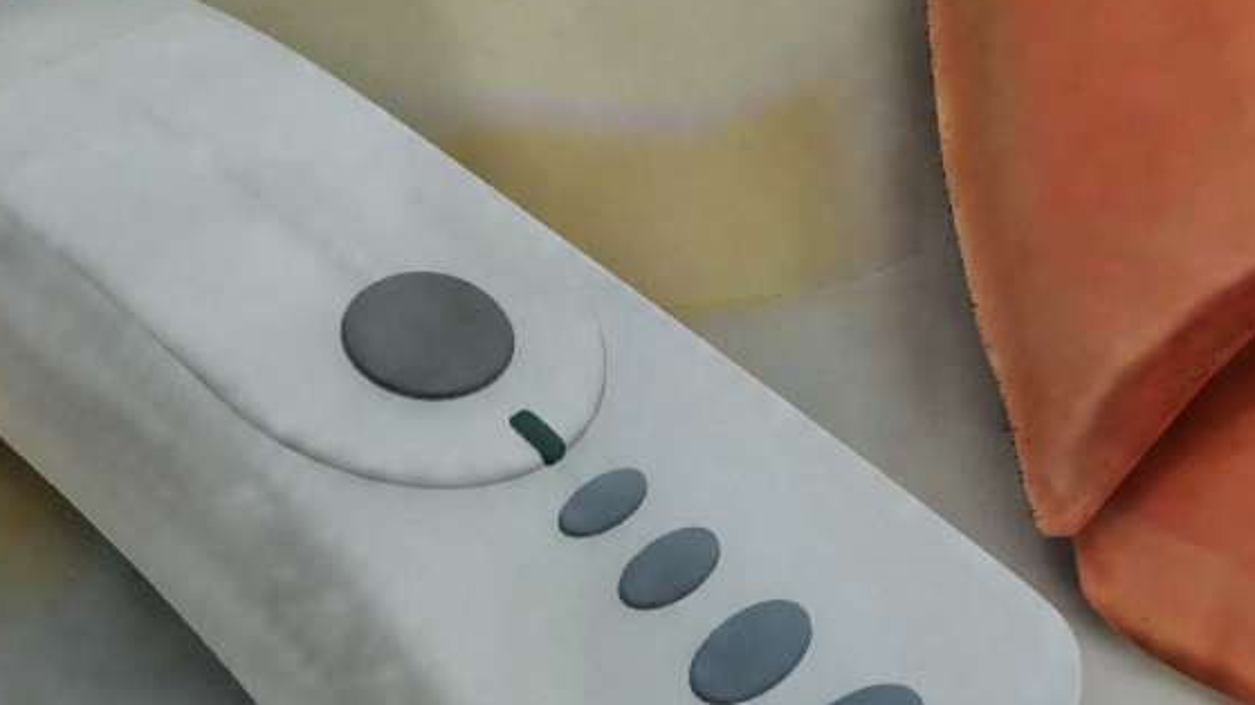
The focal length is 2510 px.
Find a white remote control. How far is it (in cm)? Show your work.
Pixel: (358, 328)
Edge pixels: (244, 688), (577, 249)
Span in pixels = √((577 − 244)² + (688 − 249)²) = 551 px
Real span ≈ 4.9 cm
Depth = focal length × real span / span in pixels = 2510 × 4.9 / 551 = 22.3 cm
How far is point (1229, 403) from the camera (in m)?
0.276
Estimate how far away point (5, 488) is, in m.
0.250
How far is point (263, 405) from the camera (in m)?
0.211
